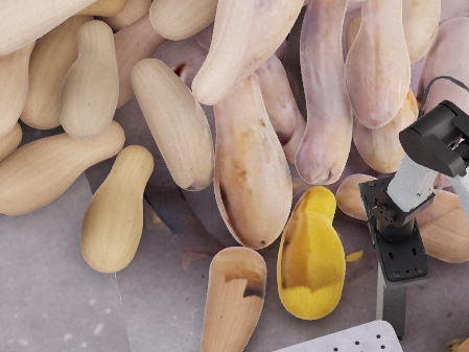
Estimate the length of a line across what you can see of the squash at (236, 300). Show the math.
Actual size ~ 10.1 cm
Edges: (206, 297), (263, 304)
Size in the image = sqrt((263 - 206)**2 + (304 - 297)**2) = 57 px
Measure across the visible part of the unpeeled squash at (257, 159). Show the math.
Actual size ~ 13.4 cm
Edges: (214, 174), (283, 151)
Size in the image = sqrt((283 - 214)**2 + (174 - 151)**2) = 73 px
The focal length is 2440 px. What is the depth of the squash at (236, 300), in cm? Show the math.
Distance from the camera = focal length * actual size / size in the image = 2440 * 10.1 / 57 = 432.4 cm
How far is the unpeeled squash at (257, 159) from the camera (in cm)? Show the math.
Distance from the camera = focal length * actual size / size in the image = 2440 * 13.4 / 73 = 447.9 cm
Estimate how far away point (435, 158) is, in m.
3.72
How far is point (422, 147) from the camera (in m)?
3.73
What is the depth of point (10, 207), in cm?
443.6
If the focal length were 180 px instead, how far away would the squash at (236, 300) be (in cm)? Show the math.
Distance from the camera = focal length * actual size / size in the image = 180 * 10.1 / 57 = 31.9 cm
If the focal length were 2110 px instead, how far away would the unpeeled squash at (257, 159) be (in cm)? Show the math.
Distance from the camera = focal length * actual size / size in the image = 2110 * 13.4 / 73 = 387.3 cm
